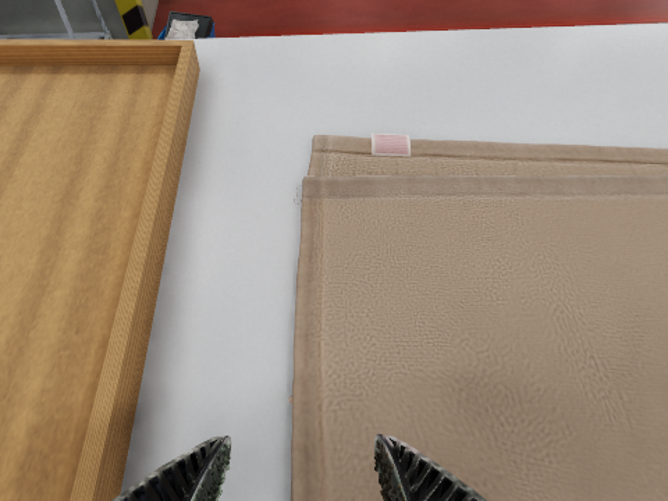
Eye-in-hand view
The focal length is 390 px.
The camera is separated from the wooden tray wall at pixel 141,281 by 187 mm.
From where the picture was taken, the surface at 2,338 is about 181 mm away.
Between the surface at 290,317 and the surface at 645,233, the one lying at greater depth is the surface at 645,233.
